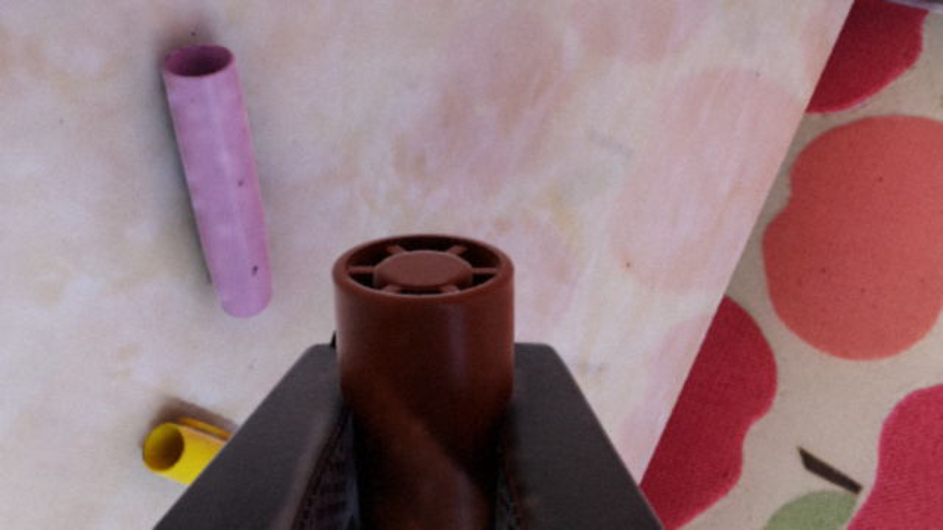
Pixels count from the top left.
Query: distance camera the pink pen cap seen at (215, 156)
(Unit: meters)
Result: It's 0.19 meters away.
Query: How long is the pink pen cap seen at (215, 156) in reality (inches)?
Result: Around 2 inches long.
